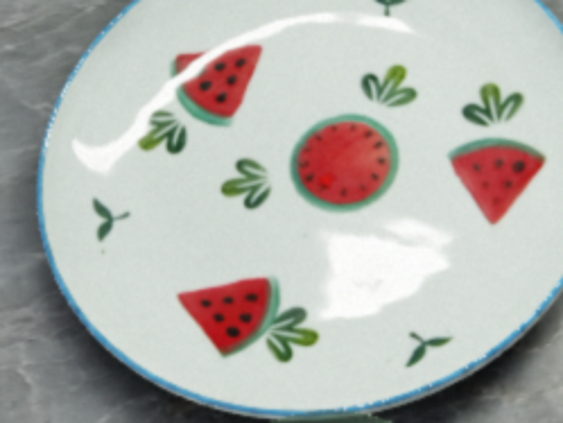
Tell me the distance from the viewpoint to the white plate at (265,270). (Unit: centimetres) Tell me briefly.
It's roughly 114.8 cm from the lens.
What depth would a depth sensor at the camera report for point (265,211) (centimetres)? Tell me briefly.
116.0 cm from the camera.
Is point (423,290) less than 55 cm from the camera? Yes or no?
no
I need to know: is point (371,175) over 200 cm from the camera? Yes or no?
no
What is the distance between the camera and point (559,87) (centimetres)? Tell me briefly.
About 116.2 cm from the camera.
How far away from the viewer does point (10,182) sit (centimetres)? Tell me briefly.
Estimated at 119.1 cm.
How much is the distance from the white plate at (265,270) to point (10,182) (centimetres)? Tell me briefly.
10.9 cm
